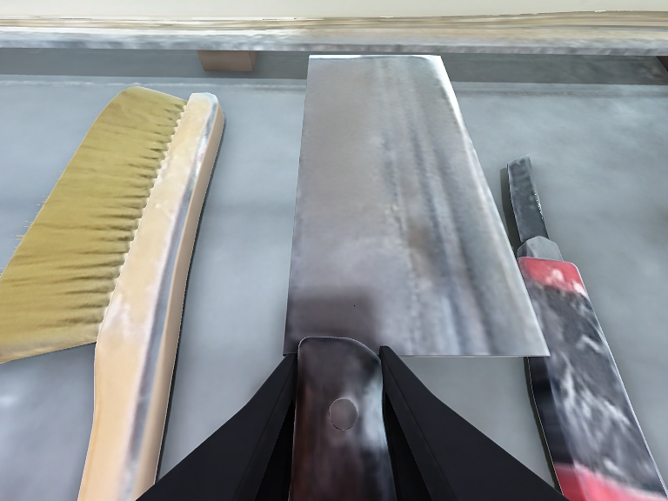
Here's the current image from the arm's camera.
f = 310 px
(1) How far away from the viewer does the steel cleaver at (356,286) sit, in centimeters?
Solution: roughly 12.5 centimeters
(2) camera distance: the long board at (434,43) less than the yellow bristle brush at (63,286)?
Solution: nope
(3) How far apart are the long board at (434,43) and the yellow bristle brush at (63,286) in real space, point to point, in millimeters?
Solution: roughly 312 millimeters
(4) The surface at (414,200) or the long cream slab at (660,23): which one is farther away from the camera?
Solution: the long cream slab at (660,23)
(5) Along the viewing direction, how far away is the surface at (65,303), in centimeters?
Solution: roughly 17.1 centimeters
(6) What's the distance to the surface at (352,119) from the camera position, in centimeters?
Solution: roughly 18.4 centimeters
